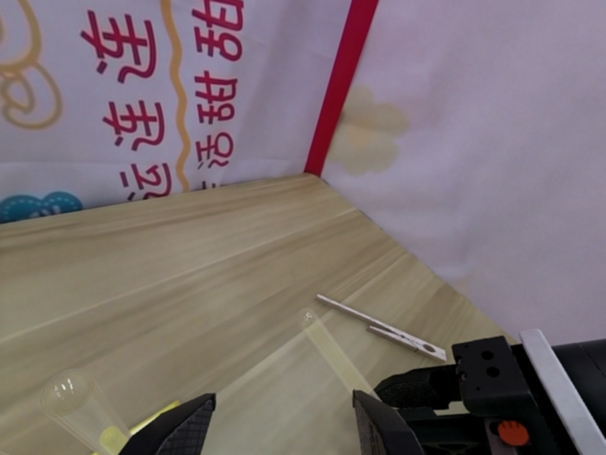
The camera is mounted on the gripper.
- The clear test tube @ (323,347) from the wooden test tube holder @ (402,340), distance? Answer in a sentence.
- From the clear test tube @ (323,347) to the wooden test tube holder @ (402,340) it is 20.5cm.
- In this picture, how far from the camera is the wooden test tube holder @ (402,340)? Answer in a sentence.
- The camera's distance to the wooden test tube holder @ (402,340) comes out to 31.8cm.
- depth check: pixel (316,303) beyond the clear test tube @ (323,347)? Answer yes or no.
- yes
